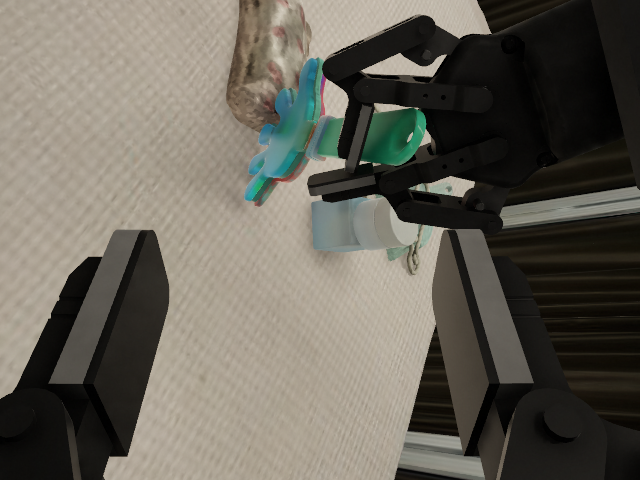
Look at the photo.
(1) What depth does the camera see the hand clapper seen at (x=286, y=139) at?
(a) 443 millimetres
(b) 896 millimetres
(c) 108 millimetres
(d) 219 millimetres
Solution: (a) 443 millimetres
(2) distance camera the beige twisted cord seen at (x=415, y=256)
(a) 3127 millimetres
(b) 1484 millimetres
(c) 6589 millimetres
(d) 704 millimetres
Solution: (d) 704 millimetres
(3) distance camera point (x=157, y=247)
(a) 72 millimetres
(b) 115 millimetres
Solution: (b) 115 millimetres
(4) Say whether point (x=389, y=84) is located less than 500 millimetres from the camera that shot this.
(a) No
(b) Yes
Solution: (b) Yes
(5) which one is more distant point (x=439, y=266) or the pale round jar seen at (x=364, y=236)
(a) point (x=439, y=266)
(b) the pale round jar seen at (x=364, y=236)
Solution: (b) the pale round jar seen at (x=364, y=236)
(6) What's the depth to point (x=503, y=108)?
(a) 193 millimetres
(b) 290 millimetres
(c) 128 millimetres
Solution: (b) 290 millimetres
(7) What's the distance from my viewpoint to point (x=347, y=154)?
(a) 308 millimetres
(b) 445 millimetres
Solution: (a) 308 millimetres
